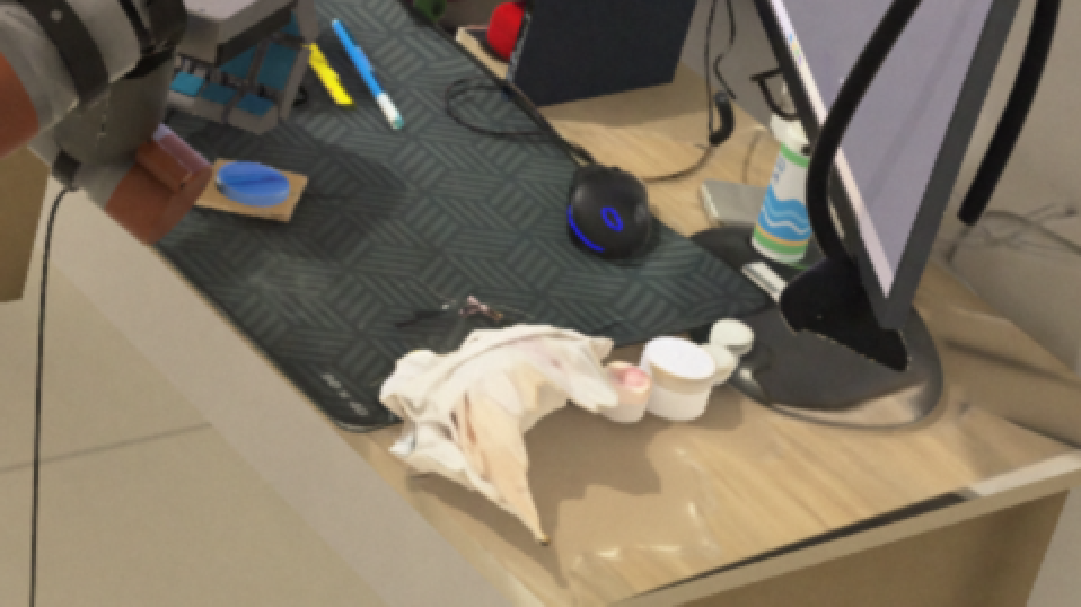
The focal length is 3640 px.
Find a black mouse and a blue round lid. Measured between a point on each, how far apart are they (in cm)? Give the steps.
Black mouse: at (599, 204), depth ≈ 272.5 cm
Blue round lid: at (256, 190), depth ≈ 264.2 cm
Gap across the image ≈ 24.6 cm
Depth gap = 272.5 - 264.2 = 8.3 cm
Distance = sqrt(gap across the image^2 + depth gap^2) = sqrt(24.6^2 + 8.3^2) = 26.0 cm
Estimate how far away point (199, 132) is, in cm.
272.4
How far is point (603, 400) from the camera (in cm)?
244.3
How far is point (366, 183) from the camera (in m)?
2.724
